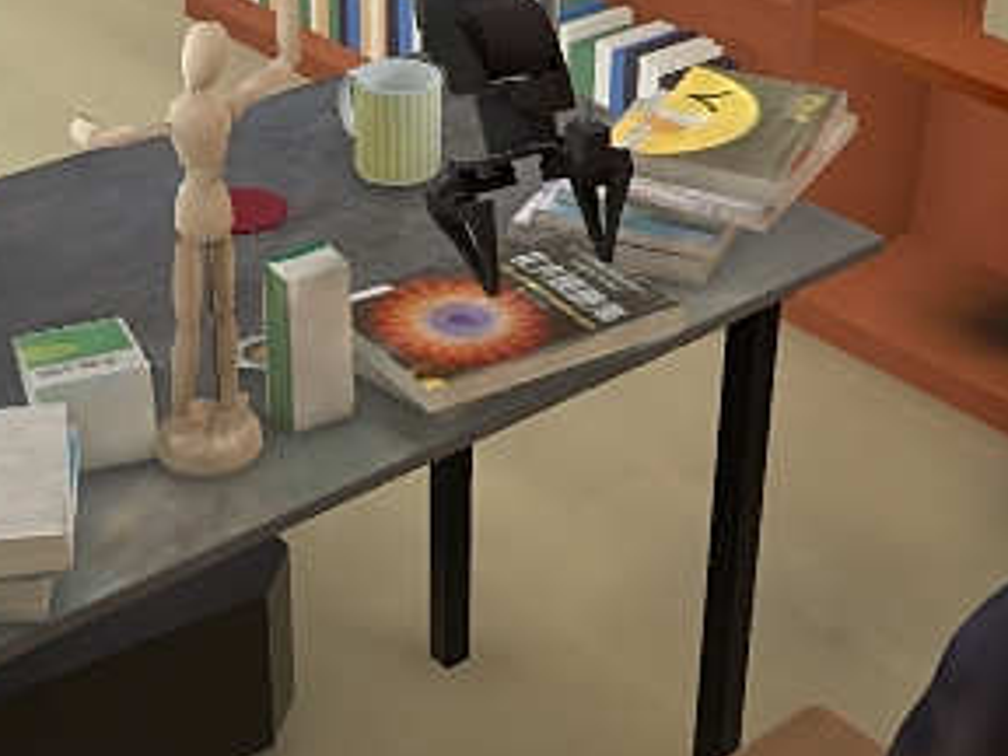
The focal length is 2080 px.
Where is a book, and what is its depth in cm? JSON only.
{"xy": [411, 320], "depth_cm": 160.9}
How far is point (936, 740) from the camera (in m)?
1.218
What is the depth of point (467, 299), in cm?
164.2
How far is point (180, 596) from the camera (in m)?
2.174
